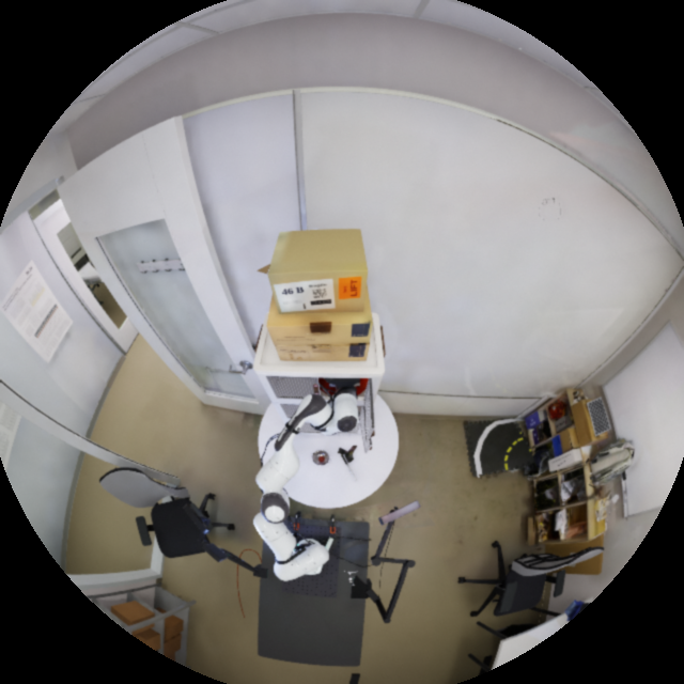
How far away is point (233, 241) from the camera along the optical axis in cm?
95.8

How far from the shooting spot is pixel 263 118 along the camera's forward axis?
545mm

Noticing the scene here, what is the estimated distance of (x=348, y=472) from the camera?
1366 mm

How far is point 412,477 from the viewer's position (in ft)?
6.441

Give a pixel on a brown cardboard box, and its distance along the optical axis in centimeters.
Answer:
(324, 351), 82.5 centimeters

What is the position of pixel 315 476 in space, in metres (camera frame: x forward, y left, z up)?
(1.348, 0.158, -0.811)

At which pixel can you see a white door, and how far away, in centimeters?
[152,183], 58.1 centimeters

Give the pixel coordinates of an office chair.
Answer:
(514,564)

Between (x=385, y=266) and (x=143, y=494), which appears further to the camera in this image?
(x=143, y=494)

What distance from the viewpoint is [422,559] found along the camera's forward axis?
147.6 centimetres

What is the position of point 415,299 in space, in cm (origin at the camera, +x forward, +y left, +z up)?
(112.7, -34.5, 19.9)

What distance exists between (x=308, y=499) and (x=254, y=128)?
177.7 cm

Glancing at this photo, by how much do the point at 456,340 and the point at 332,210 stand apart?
38.32 inches

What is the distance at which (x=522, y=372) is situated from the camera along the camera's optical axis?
150.4cm

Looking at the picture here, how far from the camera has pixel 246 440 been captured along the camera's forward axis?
213.3cm

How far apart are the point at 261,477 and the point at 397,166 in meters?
1.172

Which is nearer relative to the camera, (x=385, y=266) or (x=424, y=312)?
(x=385, y=266)

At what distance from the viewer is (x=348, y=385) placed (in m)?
0.961

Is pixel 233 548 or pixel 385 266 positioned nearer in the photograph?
pixel 385 266

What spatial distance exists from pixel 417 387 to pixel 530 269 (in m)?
1.182
